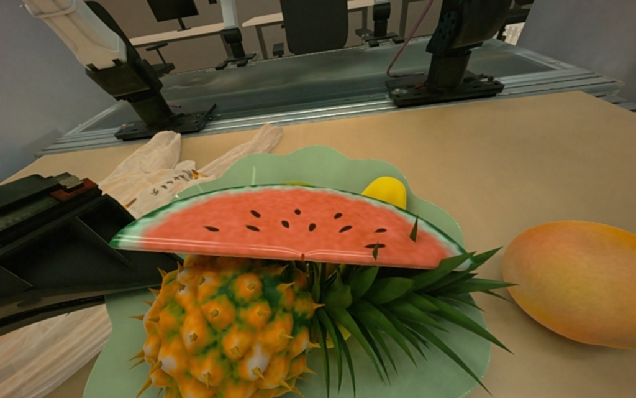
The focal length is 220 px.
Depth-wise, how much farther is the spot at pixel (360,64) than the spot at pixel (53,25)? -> Approx. 36.0 centimeters.
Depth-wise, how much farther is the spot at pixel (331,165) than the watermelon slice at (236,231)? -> Approx. 12.5 centimeters.
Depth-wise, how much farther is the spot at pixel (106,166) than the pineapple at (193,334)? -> Approx. 33.5 centimeters.
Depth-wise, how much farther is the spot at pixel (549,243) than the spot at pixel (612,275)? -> Approx. 2.3 centimeters.
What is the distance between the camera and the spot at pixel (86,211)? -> Approx. 13.6 centimeters.
